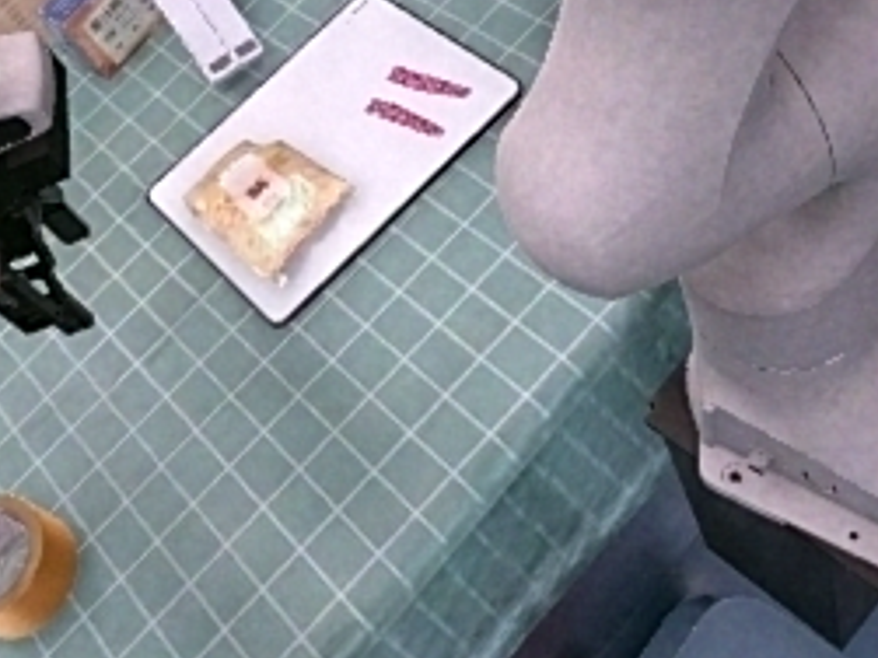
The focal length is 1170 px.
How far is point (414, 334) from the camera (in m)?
0.93
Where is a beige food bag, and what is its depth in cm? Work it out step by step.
Location: (239, 187)
Opposite edges: (228, 247), (300, 153)
Apparent size = √((300 − 228)² + (247 − 153)²) = 118 px
Physical size ≈ 10.4 cm
Depth = focal length × physical size ÷ apparent size = 1170 × 10.4 ÷ 118 = 103.1 cm
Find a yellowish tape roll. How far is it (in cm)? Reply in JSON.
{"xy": [22, 617], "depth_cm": 88.0}
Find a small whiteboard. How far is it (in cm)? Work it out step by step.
Location: (383, 162)
Opposite edges: (211, 265), (443, 33)
Apparent size = √((443 − 211)² + (265 − 33)²) = 328 px
Physical size ≈ 29.9 cm
Depth = focal length × physical size ÷ apparent size = 1170 × 29.9 ÷ 328 = 106.7 cm
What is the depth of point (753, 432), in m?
0.72
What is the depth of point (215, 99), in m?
1.15
